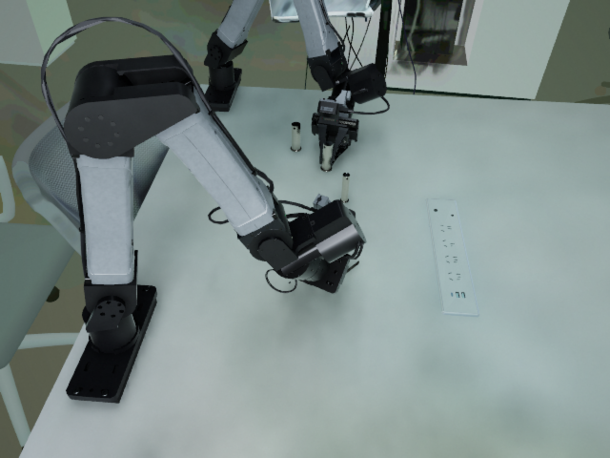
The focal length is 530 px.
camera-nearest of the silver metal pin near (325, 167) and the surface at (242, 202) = the surface at (242, 202)
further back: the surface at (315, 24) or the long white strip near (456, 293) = the surface at (315, 24)
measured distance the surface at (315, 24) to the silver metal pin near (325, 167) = 29.7 centimeters
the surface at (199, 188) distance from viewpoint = 108.0 centimeters
